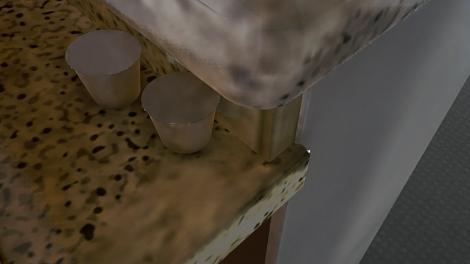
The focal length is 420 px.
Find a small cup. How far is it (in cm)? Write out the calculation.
Location: (190, 99)
Endpoints: (166, 74), (205, 144)
Size in the image = √((205 − 166)² + (144 − 74)²) = 80 px
Physical size ≈ 3.8 cm
Depth = focal length × physical size ÷ size in the image = 420 × 3.8 ÷ 80 = 19.9 cm
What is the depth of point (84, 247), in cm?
16.9
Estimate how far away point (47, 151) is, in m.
0.194
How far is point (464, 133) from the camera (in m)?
1.425
